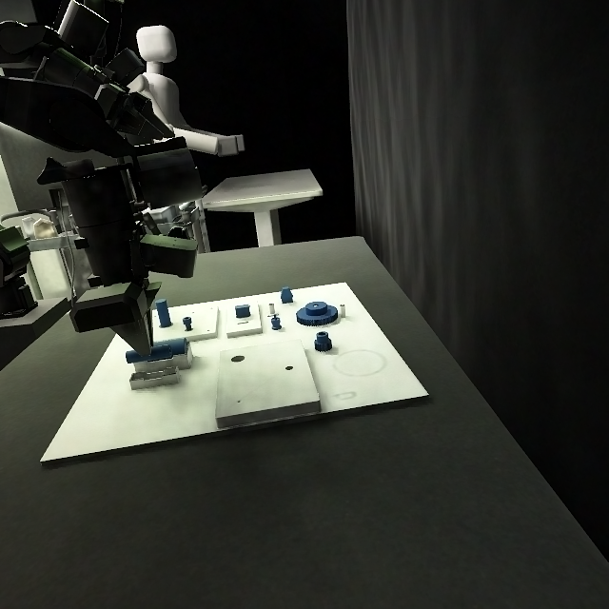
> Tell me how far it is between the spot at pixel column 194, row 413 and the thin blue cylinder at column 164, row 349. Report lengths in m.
0.092
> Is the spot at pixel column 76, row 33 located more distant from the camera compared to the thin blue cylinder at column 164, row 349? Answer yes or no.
Yes
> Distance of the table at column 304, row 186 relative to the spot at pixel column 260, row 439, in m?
2.007
